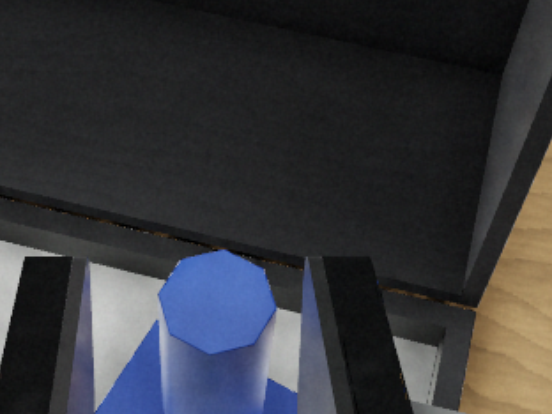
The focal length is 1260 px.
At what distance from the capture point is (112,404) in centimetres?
17.8

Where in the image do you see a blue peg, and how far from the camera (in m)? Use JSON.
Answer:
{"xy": [220, 317], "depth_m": 0.146}

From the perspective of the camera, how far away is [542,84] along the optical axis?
154mm

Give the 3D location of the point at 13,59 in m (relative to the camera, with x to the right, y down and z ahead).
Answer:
(-0.044, -0.025, 0.209)

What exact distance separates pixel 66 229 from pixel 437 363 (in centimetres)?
6.0

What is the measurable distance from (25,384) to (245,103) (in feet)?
0.346

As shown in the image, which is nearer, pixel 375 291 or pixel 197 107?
pixel 375 291

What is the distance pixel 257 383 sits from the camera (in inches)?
6.26

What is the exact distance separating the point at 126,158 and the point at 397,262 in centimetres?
4.6

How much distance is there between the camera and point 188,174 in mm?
199

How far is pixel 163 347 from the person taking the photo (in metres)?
0.155

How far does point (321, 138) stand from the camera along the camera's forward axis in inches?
8.04

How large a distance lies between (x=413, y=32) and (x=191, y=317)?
0.271ft

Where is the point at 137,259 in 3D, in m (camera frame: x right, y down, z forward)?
(-0.022, 0.008, 0.196)

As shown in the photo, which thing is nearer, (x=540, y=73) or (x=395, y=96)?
(x=540, y=73)

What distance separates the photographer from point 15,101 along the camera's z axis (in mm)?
204

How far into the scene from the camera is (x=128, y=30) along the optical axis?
0.214 metres

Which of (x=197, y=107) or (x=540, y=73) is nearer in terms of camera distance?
(x=540, y=73)
